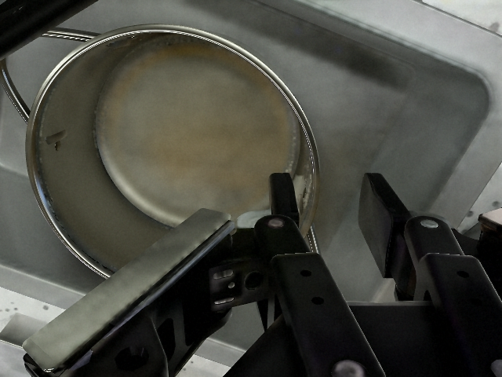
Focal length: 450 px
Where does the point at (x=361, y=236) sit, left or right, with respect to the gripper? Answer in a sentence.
In this image, the point at (x=361, y=236) sits on the gripper's right.
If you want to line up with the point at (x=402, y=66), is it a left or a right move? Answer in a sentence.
To line up with the point at (x=402, y=66), the gripper must shift right.
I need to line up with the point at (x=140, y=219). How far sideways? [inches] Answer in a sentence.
Taken left-right from the claw, the point at (x=140, y=219) is located 3.6 inches left.
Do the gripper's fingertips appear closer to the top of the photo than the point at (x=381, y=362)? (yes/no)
Yes.
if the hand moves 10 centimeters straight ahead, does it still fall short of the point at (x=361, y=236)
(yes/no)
No.
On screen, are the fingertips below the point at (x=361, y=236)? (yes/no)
No.
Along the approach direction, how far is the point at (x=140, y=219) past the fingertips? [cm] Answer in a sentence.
Projected onto the approach axis, the distance from the fingertips to the point at (x=140, y=219) comes to 7.9 centimeters.
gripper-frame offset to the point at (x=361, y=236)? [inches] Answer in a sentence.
The fingertips will meet the point at (x=361, y=236) after a gripper-frame move of 1.2 inches right, 1.9 inches down and 1.9 inches forward.
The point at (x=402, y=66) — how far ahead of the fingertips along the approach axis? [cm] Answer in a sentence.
Measured along the approach axis, the fingertips are short of the point at (x=402, y=66) by 7.8 centimeters.
